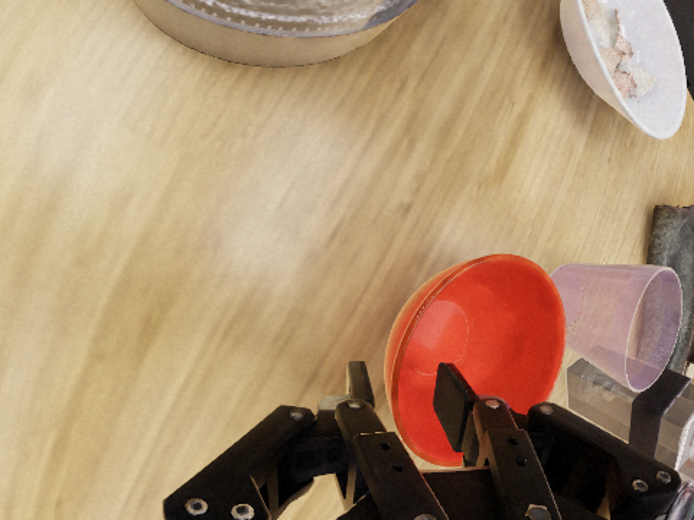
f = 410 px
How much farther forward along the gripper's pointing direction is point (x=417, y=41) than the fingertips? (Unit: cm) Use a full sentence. The forward offset of point (x=417, y=41) from the gripper's fingertips along the approach axis is 6.5 centimetres.
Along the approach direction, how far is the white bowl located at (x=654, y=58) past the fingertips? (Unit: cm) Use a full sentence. The gripper's remaining advance to be level with the white bowl located at (x=654, y=58) is 11.0 centimetres.
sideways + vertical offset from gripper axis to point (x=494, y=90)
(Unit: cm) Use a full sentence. The in-plane displacement from the gripper axis to point (x=494, y=90) amounts to 6.9 centimetres to the right and 14.8 centimetres up.
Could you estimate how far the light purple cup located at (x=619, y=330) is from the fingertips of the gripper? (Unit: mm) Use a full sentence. Measured at the fingertips, my distance to the light purple cup located at (x=619, y=330) is 128 millimetres.
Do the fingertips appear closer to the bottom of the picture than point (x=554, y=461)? No.
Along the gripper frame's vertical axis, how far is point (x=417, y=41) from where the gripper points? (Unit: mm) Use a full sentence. In the gripper's frame, the vertical correction needed to align with point (x=417, y=41) is 168 millimetres up.
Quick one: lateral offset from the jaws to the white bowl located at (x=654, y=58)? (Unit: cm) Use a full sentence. Seen from the wrist camera, the white bowl located at (x=654, y=58) is offset from the fingertips by 24.3 centimetres to the right.
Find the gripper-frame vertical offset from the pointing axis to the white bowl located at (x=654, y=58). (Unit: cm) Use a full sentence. The up/down move of the end effector in its own frame that lines it up with the white bowl located at (x=654, y=58) is 21.9 centimetres up.
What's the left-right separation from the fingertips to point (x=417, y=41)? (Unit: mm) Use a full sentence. The horizontal offset in the image from the tool tip to point (x=417, y=41) is 18 millimetres to the right.
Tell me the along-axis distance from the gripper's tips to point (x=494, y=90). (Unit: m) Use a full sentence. The fingertips would draw even with point (x=494, y=90) after a forward move of 0.081 metres.
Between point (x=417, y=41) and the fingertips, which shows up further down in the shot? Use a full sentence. The fingertips are further down in the shot.
